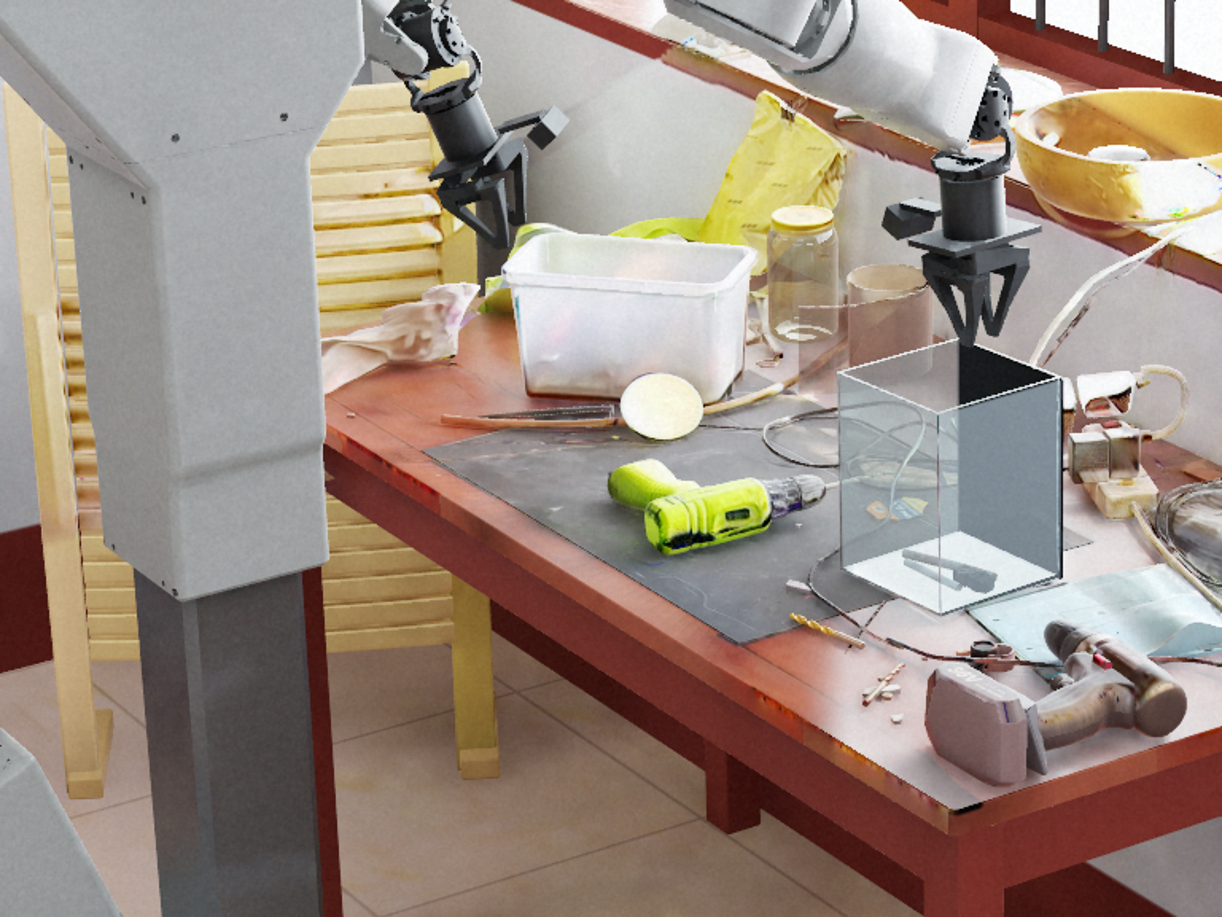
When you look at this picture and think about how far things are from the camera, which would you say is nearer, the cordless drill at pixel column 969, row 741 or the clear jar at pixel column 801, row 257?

the cordless drill

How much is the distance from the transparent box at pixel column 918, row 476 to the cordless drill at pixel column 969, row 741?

0.36 metres

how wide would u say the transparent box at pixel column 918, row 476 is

0.21 metres

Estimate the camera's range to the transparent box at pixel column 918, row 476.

3.52 metres

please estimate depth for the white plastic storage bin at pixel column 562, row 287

4.05 metres

